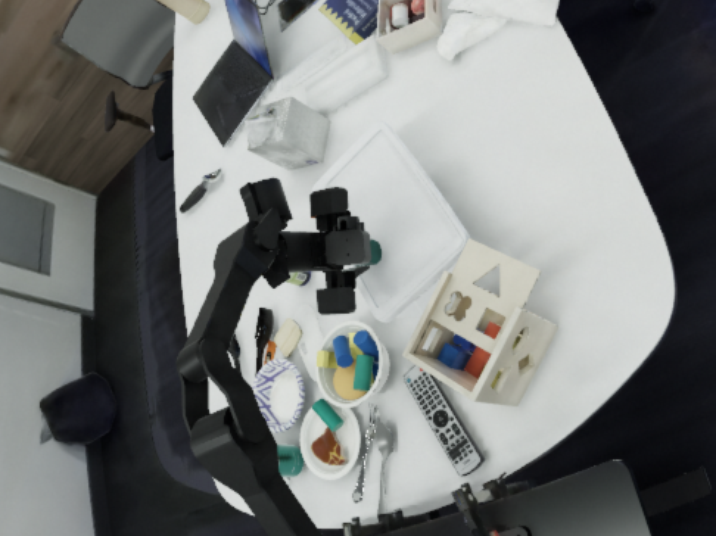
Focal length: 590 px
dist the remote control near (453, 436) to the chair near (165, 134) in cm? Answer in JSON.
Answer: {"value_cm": 213.8}
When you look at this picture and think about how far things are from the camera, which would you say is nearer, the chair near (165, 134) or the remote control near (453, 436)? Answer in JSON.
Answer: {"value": "remote control"}
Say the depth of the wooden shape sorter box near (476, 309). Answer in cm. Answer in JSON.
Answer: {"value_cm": 80.1}
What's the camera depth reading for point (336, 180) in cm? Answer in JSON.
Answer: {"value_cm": 107.3}
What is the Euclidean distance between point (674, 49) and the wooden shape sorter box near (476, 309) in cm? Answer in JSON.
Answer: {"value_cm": 134.3}
